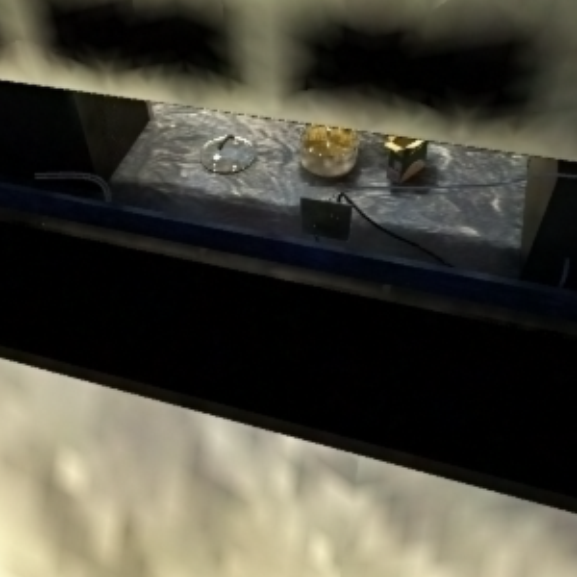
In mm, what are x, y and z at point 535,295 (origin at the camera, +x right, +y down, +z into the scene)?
(544, 11, 1521)

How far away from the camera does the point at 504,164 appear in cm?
189.7

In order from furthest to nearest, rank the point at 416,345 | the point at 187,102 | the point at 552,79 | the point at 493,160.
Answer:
the point at 493,160 → the point at 416,345 → the point at 187,102 → the point at 552,79

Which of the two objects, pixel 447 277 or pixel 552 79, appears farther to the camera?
pixel 447 277

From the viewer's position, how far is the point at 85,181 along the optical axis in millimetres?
1809

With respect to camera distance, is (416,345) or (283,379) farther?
(283,379)

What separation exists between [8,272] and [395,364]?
1.206 metres

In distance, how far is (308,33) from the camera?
113.4cm

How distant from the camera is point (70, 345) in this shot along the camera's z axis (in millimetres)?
2279

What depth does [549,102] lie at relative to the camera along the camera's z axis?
44.48 inches

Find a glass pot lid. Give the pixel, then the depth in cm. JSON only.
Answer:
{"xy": [225, 160], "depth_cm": 188.1}

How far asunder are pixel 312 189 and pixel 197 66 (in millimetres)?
659

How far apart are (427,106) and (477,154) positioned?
2.594 ft

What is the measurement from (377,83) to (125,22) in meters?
0.493

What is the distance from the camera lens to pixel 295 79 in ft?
3.987

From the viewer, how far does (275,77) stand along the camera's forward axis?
1.222 m

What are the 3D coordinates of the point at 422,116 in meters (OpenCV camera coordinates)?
(0.244, -0.317, 1.211)

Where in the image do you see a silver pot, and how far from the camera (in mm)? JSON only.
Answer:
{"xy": [335, 164], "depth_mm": 1807}

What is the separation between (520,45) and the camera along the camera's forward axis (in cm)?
106.3
